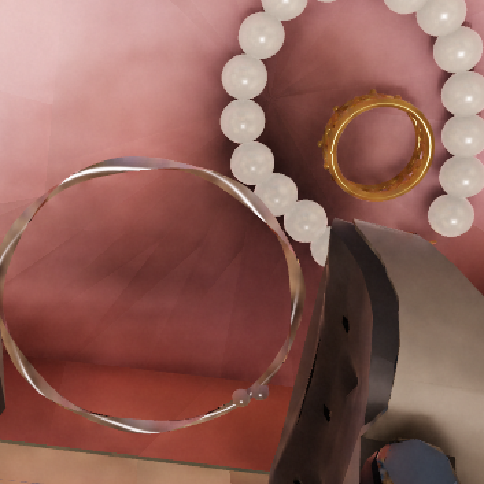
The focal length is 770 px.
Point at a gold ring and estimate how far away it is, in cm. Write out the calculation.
Position in the image: (348, 114)
Edges: (324, 169), (429, 123)
Span in pixels = √((429 - 324)² + (169 - 123)²) = 115 px
Real span ≈ 2.4 cm
Depth = focal length · real span / span in pixels = 770 · 2.4 / 115 = 16.1 cm
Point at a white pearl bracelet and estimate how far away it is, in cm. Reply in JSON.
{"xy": [468, 180], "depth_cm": 17.0}
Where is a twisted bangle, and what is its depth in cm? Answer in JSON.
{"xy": [221, 181], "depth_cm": 12.2}
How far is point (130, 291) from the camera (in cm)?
19.2
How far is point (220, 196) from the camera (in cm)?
18.3
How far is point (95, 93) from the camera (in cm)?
17.7
